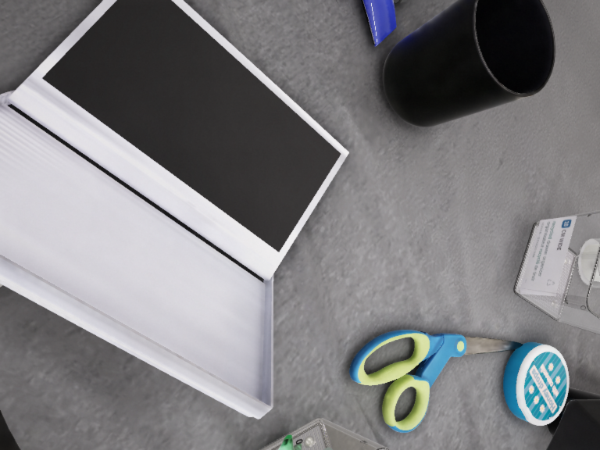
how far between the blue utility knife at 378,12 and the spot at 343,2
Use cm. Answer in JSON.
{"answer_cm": 3.0}
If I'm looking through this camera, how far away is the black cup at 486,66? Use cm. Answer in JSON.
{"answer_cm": 26.2}
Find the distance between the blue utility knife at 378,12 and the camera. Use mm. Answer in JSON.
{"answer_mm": 343}
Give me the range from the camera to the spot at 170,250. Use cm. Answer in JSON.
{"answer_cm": 24.3}
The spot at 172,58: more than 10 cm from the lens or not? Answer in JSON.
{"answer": true}
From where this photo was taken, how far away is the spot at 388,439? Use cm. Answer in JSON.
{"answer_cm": 34.6}
